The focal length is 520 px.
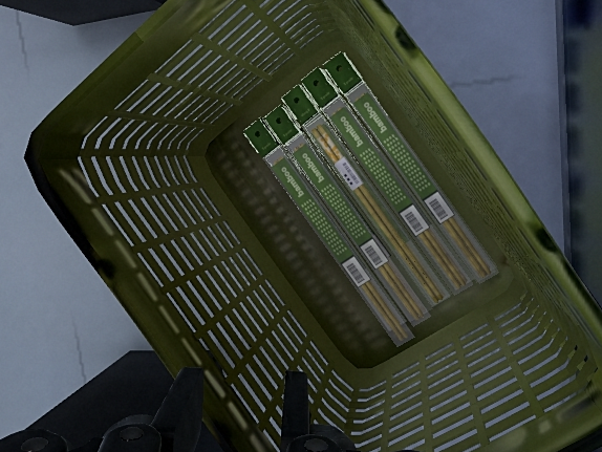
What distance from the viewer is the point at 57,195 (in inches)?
16.50

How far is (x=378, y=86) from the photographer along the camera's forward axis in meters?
0.572

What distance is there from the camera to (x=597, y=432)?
0.355 meters

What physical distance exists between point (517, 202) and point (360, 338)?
1.092ft

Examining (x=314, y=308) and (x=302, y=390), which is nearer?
(x=302, y=390)

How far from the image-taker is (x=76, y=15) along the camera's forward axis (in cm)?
59.8

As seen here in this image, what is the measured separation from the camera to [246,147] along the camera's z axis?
2.029 ft

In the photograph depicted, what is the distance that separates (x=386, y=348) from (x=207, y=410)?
0.880 ft

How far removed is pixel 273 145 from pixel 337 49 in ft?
0.415

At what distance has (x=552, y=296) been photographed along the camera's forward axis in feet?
1.359

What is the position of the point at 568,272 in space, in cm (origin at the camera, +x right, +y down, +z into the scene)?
(17.4, 3.0, 34.1)

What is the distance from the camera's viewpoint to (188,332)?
0.452 meters

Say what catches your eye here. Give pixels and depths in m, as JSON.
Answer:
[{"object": "green plastic basket", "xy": [438, 130], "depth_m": 0.406}, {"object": "green chopstick pack", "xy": [340, 256], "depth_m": 0.594}]

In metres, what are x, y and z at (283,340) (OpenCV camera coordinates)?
(-0.019, 0.122, 0.559)

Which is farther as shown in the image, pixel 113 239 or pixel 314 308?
pixel 314 308

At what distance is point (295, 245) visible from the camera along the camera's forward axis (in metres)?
0.627

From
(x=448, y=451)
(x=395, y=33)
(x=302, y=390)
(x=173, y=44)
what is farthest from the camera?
(x=448, y=451)

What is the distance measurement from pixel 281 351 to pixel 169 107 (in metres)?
0.270
